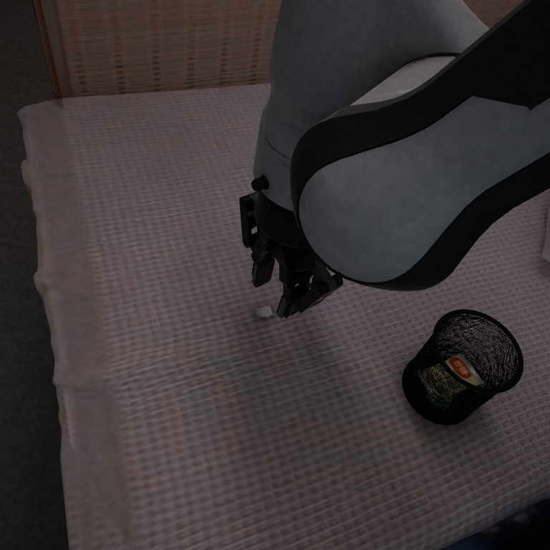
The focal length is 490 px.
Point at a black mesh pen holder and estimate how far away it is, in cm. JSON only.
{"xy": [459, 413], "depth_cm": 50.5}
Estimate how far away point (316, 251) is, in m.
0.26
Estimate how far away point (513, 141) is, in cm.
17.9
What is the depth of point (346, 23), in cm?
26.8
